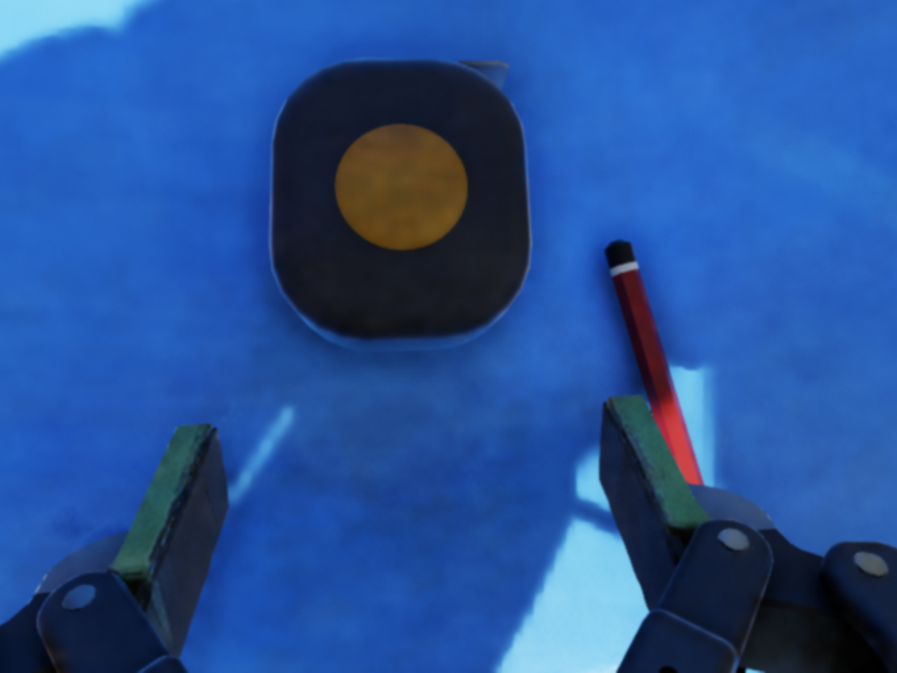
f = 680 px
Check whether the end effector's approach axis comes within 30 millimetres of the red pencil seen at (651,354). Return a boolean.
false
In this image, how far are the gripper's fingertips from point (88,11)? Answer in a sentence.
The straight-line distance between the gripper tips and point (88,11) is 141 millimetres.
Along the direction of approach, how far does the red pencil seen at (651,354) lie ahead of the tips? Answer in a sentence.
The approach-axis offset between the TCP and the red pencil seen at (651,354) is 16 millimetres.
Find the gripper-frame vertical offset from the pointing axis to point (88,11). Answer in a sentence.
The gripper's vertical error to point (88,11), expressed in its own frame, is 84 millimetres up.
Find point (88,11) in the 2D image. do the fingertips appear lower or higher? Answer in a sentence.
The fingertips are lower in the 2D image.
